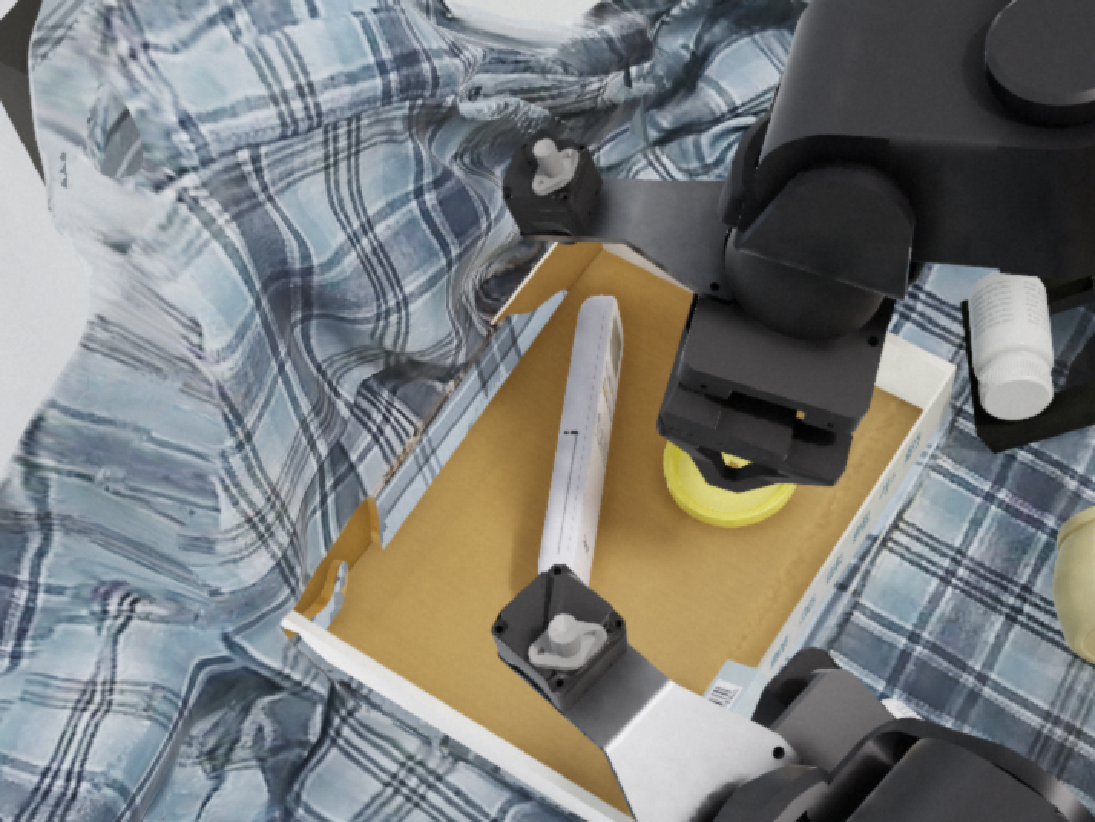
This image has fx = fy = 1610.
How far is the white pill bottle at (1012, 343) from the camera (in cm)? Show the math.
True size ≈ 3.3 cm
Edge pixels: (972, 347), (1051, 341)
Size in the image = √((1051 - 972)² + (347 - 341)²) = 79 px
Distance from the camera = focal length × true size / size in the image = 1610 × 3.3 / 79 = 67.3 cm
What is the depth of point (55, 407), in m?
0.59
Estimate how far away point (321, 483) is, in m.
0.63
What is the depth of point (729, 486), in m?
0.63
